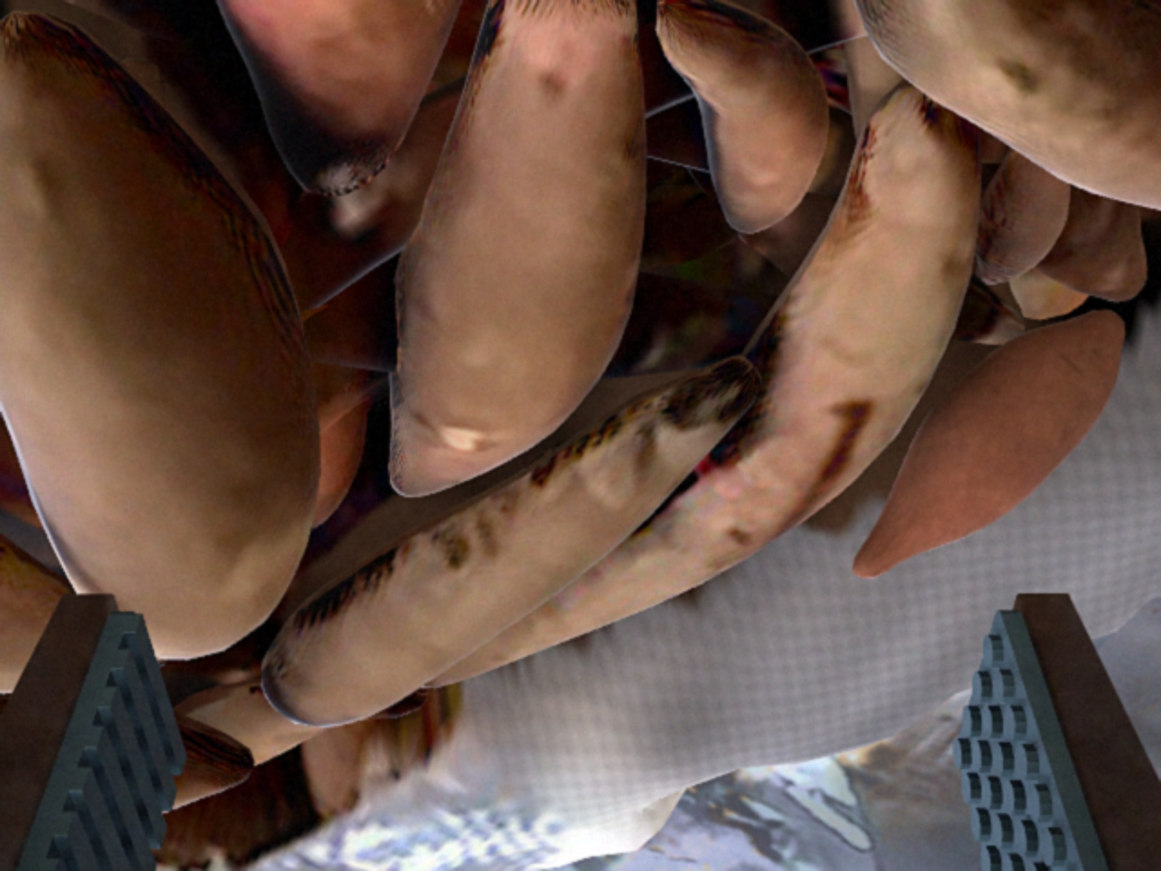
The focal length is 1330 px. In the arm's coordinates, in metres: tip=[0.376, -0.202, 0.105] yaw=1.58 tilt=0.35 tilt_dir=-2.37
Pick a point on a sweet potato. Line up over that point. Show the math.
Sweet potato: at (521, 231)
Going straight down, the gripper lands at: (708, 311)
Error right in the picture ≈ -0.017 m
Error up in the picture ≈ 0.026 m
Picture right, in the arm's axes = (cos(yaw), sin(yaw)) = (cos(1.58), sin(1.58)) = (-0.009, 1.000)
Picture up, in the arm's axes = (-sin(yaw), cos(yaw)) = (-1.000, -0.009)
Move = error right × picture right + error up × picture up = -0.017 × (-0.009, 1.000) + 0.026 × (-1.000, -0.009) = (-0.026, -0.017) m
New position = tip + move = (0.376, -0.202) + (-0.026, -0.017) = (0.350, -0.219) m
Distance to move = √((-0.026)² + (-0.017)²) = 0.031 m
Lined up already (within 0.02 m)? 0.031 ≥ 0.02, so no
